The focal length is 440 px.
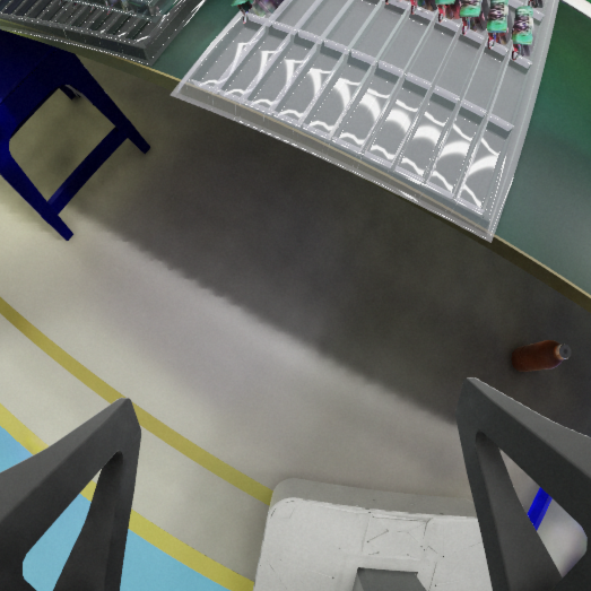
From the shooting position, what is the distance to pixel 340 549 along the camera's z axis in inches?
28.99

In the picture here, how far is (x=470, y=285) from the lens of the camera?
1086 millimetres

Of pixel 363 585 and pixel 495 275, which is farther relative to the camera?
pixel 495 275

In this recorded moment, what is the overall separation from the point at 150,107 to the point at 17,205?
0.509 meters

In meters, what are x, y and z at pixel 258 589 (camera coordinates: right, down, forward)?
(-0.073, 0.567, 0.718)

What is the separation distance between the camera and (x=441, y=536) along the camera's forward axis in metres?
0.738

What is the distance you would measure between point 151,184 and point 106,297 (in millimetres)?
333

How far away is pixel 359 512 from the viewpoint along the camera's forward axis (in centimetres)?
75.2

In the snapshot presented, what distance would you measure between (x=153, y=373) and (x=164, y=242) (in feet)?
1.113

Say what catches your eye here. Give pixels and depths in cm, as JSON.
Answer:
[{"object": "green circuit board", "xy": [524, 34], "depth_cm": 35.0}, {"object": "reddish-brown bottle", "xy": [524, 362], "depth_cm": 96.6}]

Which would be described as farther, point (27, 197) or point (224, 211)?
point (224, 211)

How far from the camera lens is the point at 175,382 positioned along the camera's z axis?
1.036 metres

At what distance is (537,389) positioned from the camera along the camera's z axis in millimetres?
1027

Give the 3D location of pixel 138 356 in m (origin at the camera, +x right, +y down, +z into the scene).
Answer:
(-0.393, 0.154, 1.049)

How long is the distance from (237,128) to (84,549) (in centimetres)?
122.6

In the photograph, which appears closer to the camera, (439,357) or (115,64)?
(115,64)

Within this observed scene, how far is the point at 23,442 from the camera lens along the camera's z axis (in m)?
0.995

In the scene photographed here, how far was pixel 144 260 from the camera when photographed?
3.613ft
